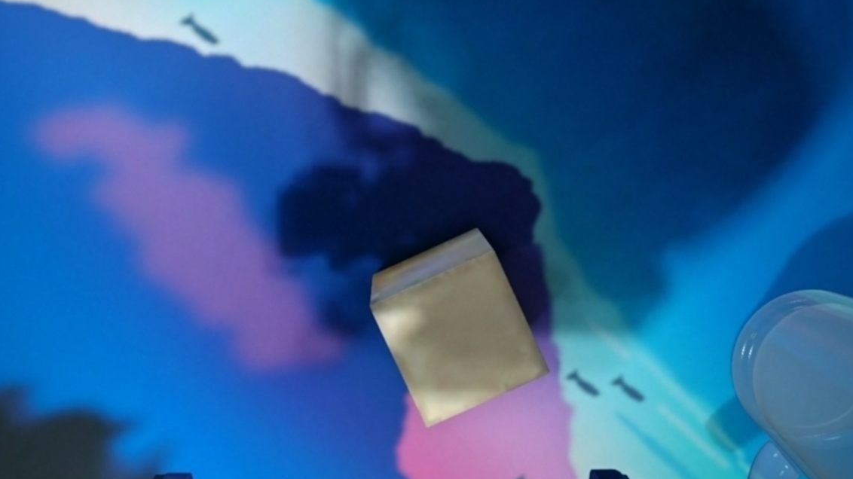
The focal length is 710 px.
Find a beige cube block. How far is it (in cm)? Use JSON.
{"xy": [441, 303], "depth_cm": 26.2}
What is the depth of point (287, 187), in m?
0.311
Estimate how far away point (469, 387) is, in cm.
26.4
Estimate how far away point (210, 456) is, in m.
0.319
